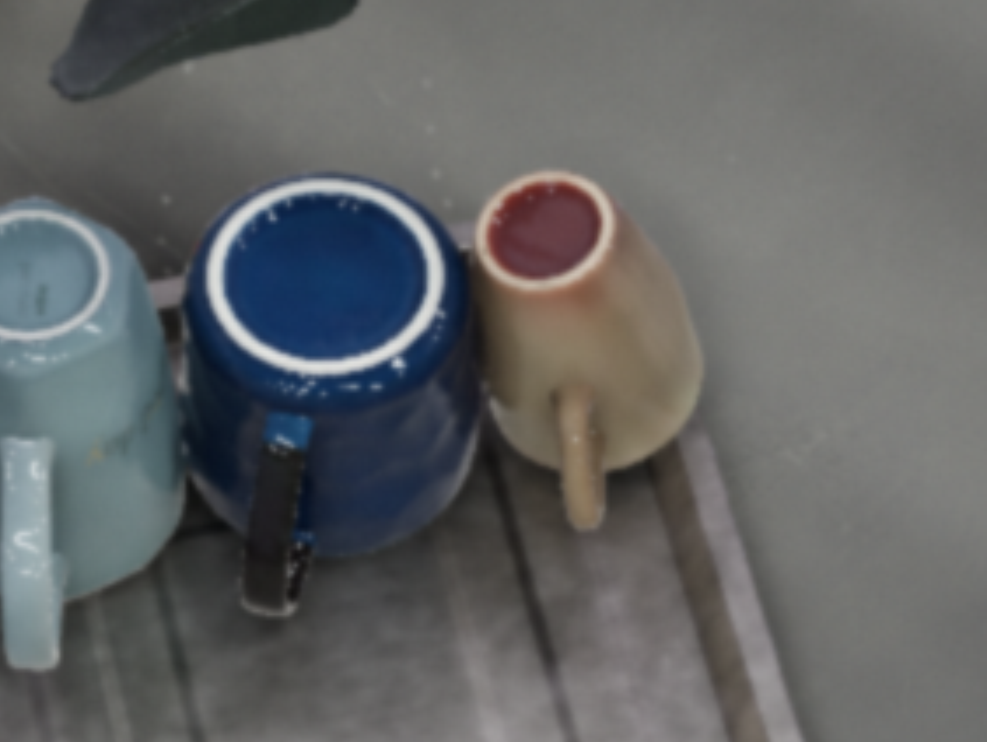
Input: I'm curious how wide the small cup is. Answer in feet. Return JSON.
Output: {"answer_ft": 0.2}
